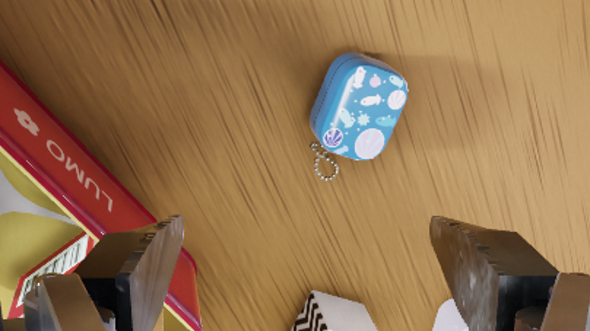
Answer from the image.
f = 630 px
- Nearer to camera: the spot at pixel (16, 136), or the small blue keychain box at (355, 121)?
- the spot at pixel (16, 136)
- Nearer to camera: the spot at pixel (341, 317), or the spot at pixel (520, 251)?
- the spot at pixel (520, 251)
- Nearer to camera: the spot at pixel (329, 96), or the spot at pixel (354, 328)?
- the spot at pixel (329, 96)
